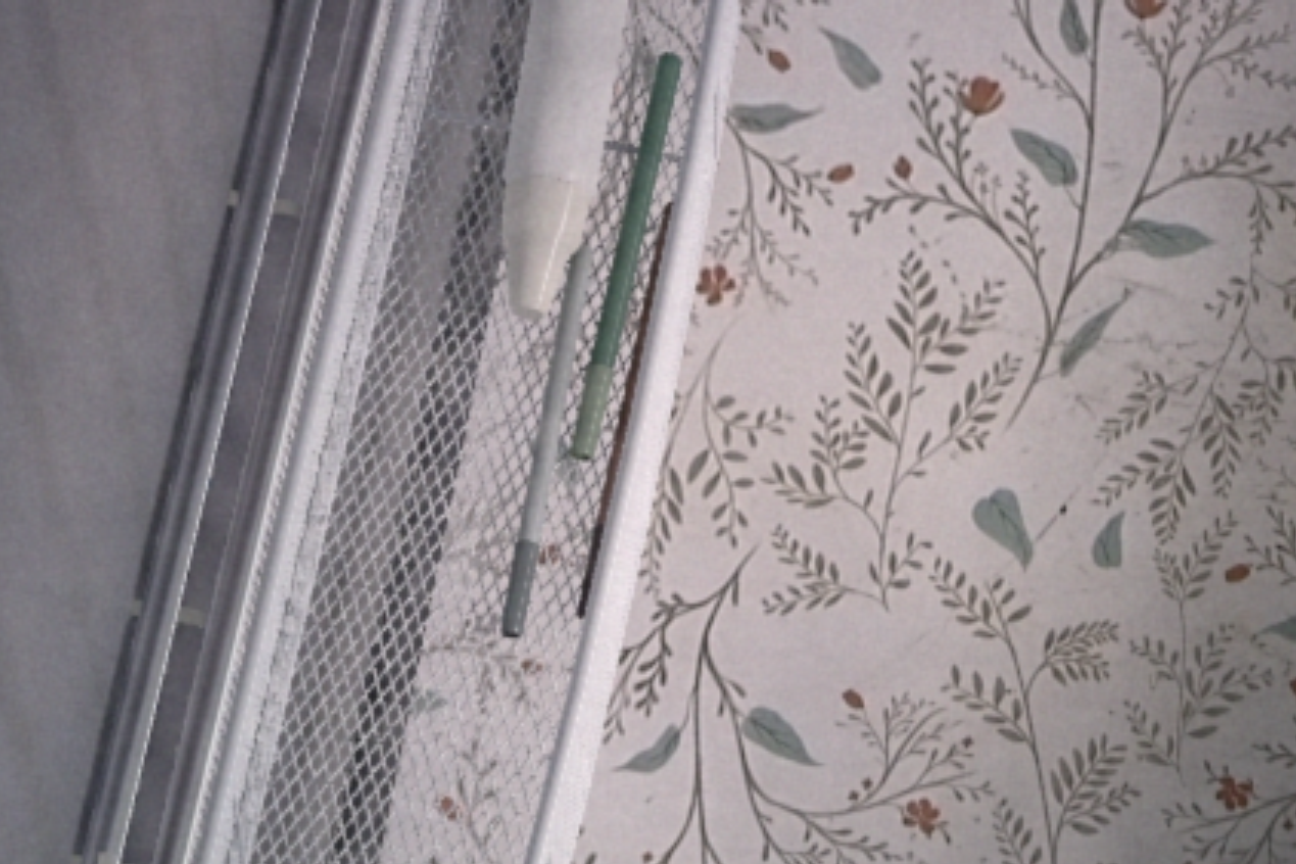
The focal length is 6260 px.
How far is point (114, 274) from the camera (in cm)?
165.7
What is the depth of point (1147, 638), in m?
2.29
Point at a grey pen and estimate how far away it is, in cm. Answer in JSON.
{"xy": [546, 451], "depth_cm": 193.0}
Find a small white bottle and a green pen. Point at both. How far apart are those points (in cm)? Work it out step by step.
Small white bottle: at (577, 32), depth ~ 195.5 cm
Green pen: at (583, 433), depth ~ 193.2 cm
Gap in the image plane ~ 12.6 cm
Depth gap = 195.5 - 193.2 = 2.3 cm
Distance = sqrt(gap in the image plane**2 + depth gap**2) = sqrt(12.6**2 + 2.3**2) = 12.8 cm
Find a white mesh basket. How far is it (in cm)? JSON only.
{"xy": [595, 657], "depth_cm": 181.4}
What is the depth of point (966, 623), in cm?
229.2
